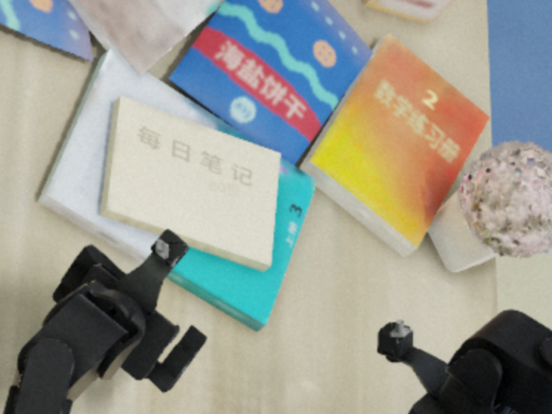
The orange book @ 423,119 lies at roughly 280 cm from the camera.
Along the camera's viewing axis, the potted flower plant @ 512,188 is 265 cm out.
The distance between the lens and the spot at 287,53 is 274 cm.
